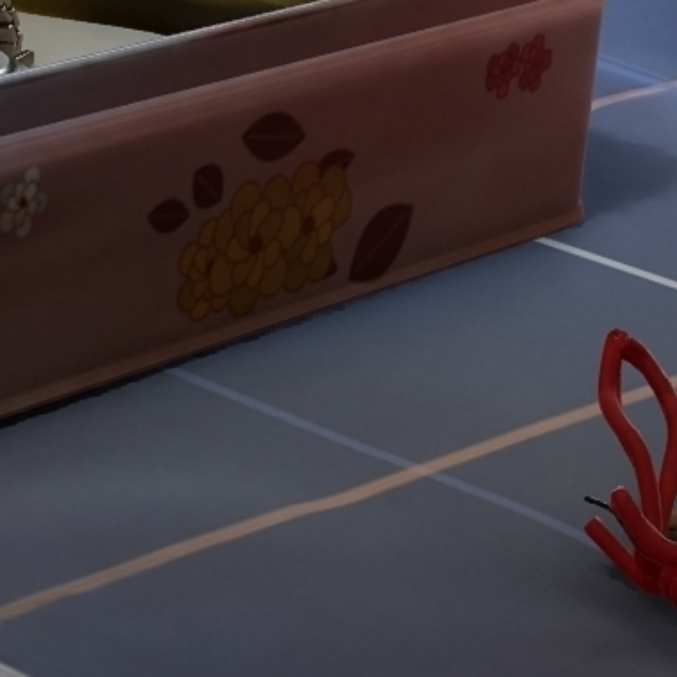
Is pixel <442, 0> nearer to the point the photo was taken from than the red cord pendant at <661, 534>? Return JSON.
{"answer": false}
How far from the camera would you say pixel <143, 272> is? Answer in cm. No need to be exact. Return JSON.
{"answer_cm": 55}
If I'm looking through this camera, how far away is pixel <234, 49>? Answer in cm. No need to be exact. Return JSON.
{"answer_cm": 55}
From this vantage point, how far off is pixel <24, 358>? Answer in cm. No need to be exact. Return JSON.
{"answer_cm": 53}
